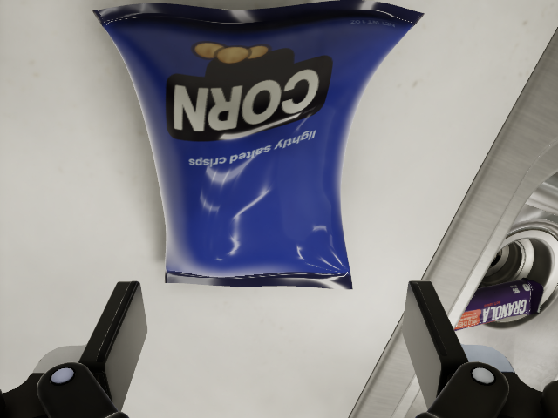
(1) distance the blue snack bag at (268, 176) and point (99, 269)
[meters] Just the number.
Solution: 0.124
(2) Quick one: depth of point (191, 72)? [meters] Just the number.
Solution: 0.194
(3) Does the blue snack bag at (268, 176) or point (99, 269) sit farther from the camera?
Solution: point (99, 269)
